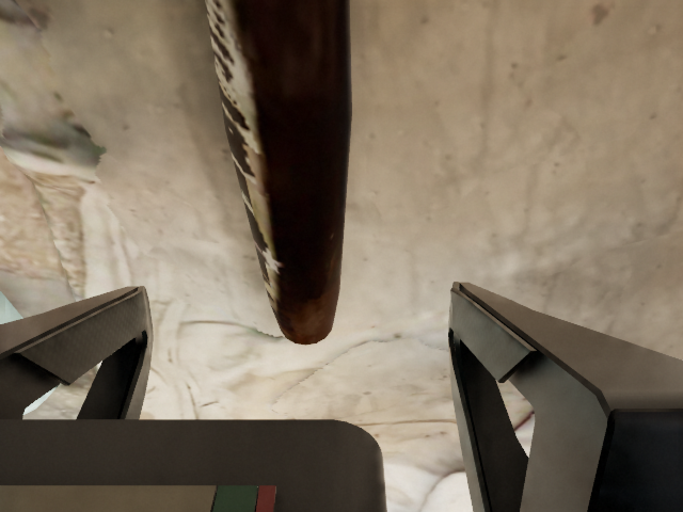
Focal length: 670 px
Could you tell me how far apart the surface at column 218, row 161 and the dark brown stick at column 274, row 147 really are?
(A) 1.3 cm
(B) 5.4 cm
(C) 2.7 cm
B
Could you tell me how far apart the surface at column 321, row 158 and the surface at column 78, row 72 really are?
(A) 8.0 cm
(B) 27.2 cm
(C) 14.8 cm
A
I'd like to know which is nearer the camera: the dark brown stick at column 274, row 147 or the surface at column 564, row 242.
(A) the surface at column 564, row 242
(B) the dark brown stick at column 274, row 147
B
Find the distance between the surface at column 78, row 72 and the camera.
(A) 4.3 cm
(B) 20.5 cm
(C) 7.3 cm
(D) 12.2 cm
B
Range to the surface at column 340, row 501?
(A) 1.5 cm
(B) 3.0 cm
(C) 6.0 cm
C
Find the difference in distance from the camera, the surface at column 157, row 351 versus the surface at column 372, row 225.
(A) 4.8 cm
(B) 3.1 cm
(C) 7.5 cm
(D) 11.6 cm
C
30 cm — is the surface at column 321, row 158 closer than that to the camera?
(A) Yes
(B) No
A
